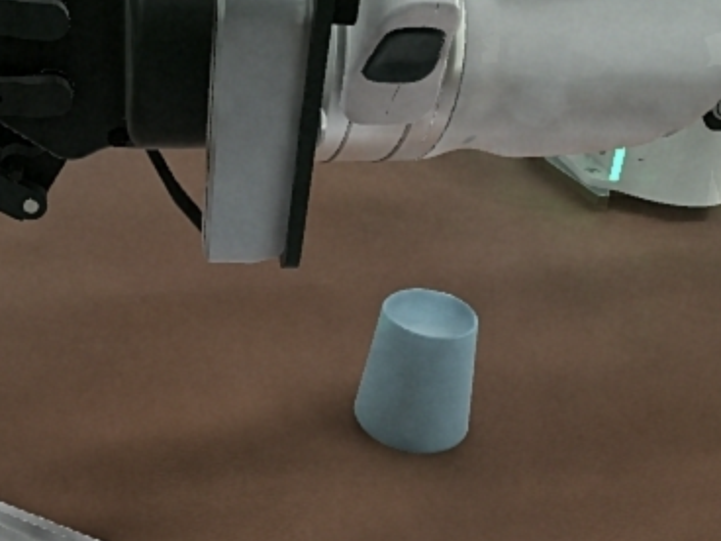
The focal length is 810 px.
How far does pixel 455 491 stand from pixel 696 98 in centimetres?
26.6

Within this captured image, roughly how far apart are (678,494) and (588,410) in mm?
82

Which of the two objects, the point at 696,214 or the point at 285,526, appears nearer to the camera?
the point at 285,526

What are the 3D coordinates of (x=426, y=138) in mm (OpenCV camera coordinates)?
(23, -48, 297)

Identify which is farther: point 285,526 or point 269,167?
point 285,526

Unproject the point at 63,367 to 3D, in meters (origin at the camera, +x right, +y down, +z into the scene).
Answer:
(-0.204, 0.067, 0.537)

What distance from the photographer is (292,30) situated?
8.06 inches

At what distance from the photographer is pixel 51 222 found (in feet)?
2.372

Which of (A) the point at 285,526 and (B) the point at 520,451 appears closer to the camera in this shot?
(A) the point at 285,526

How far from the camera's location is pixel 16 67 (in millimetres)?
261

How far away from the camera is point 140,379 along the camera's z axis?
539mm

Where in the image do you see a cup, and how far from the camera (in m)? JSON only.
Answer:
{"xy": [435, 389], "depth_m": 0.497}

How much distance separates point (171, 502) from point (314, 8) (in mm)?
325

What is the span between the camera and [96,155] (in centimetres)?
87.9

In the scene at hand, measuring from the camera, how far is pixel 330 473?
48.7 centimetres

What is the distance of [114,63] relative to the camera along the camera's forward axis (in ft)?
0.892

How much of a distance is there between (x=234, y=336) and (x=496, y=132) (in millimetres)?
339

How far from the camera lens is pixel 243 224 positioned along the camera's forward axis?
0.233 metres
